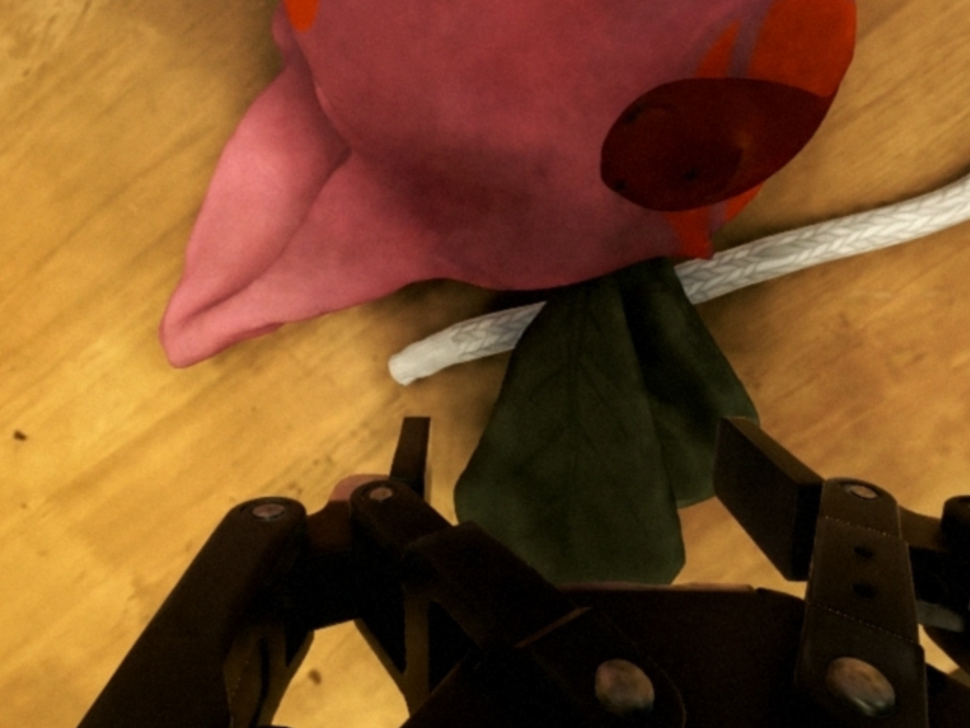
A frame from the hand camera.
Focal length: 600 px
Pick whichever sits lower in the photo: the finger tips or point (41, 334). the finger tips
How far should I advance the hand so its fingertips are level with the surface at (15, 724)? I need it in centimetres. 5.2 cm
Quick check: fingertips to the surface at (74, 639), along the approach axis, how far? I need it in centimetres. 5.2 cm
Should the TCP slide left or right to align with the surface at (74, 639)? left
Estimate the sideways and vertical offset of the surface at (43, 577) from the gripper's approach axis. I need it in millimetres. 190 mm left, then 80 mm down
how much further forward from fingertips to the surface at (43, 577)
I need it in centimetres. 5.2 cm
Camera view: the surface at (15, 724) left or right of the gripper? left
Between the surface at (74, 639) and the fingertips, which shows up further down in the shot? the surface at (74, 639)
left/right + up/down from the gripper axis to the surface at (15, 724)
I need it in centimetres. 21.1 cm left, then 14.8 cm down
